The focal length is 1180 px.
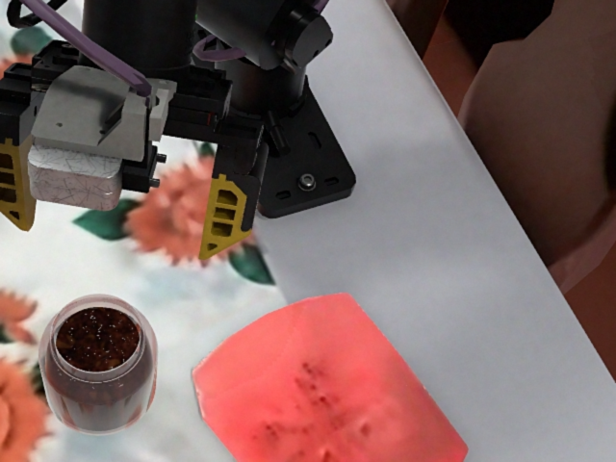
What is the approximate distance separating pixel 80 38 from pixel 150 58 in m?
0.097

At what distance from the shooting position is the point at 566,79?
754mm

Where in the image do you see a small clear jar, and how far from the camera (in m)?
(75, 362), 0.660 m

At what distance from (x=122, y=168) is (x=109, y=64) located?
0.062 m

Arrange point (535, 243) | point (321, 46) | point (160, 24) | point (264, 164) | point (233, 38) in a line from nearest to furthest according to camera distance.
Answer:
point (160, 24), point (264, 164), point (233, 38), point (321, 46), point (535, 243)

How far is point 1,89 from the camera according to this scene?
2.002 ft

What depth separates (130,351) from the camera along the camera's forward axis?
0.668 m

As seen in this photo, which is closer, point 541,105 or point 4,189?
point 4,189

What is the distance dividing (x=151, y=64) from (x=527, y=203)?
33.5 centimetres

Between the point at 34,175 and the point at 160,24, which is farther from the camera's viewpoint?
the point at 160,24

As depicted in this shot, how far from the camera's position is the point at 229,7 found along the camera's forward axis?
27.74 inches

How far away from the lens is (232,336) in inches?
28.89

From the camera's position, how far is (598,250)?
30.68 inches

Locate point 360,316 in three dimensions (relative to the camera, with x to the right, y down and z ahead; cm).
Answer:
(3.3, 5.4, 75.2)

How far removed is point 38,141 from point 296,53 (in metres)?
0.227

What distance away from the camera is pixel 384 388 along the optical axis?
0.726 metres

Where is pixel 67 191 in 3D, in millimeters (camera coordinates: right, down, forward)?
(-110, -18, 540)

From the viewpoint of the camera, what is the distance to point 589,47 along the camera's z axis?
0.727 meters
